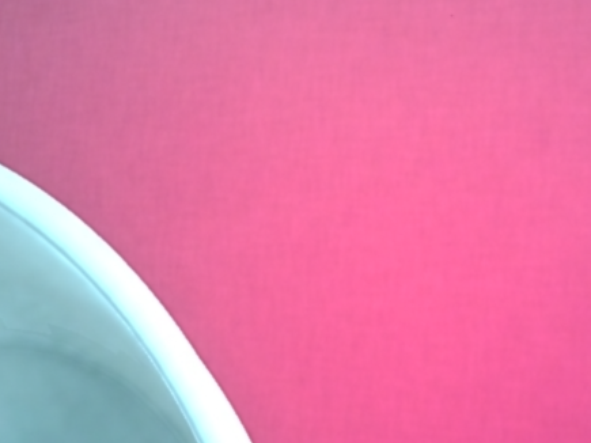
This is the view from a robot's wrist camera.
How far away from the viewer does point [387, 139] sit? 15.3 centimeters.
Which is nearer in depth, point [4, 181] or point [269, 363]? Point [4, 181].
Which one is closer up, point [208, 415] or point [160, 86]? Point [208, 415].
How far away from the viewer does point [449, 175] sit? 15.0 centimeters.
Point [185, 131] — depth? 16.6 centimeters.
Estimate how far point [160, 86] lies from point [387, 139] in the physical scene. 3.8 centimeters.
